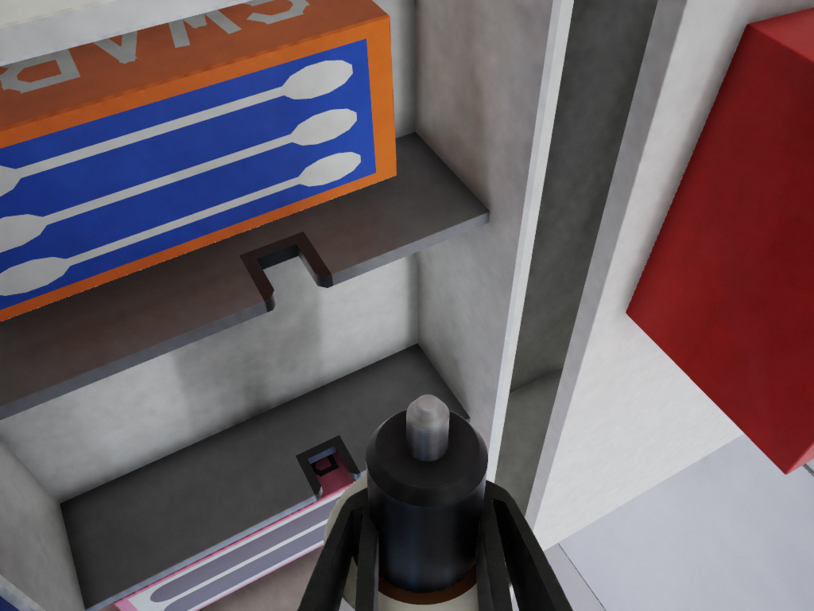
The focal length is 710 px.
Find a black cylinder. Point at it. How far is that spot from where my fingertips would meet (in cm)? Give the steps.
Where the fingertips would meet: pixel (422, 501), depth ≈ 16.0 cm
Black cylinder: pixel (443, 500), depth ≈ 13.0 cm
Ahead = object depth - fingertip depth = 13.0 - 16.0 = -3.0 cm
Right of the fingertips ≈ 0.3 cm
Down from the fingertips ≈ -0.9 cm
Total distance = √(ahead² + right² + down²) = √((-3.0)² + 0.3² + (-0.9)²) = 3.1 cm
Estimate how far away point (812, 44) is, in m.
0.120
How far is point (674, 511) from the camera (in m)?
0.579
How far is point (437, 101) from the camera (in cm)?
17.3
